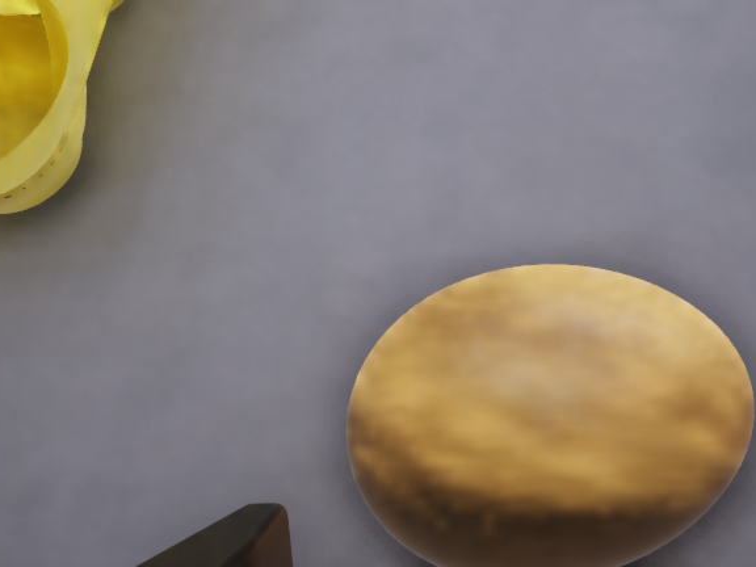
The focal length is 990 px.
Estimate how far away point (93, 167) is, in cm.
19.1
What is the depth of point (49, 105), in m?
0.196
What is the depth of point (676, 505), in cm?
12.4
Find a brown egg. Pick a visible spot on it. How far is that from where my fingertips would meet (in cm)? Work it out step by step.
Where the fingertips would meet: at (605, 541), depth ≈ 11.0 cm
Brown egg: at (545, 393), depth ≈ 11.9 cm
Ahead = object depth − fingertip depth = 11.9 − 11.0 = 0.9 cm
Right of the fingertips ≈ -0.6 cm
Down from the fingertips ≈ -1.5 cm
Total distance = √(ahead² + right² + down²) = √(0.9² + (-0.6)² + (-1.5)²) = 1.8 cm
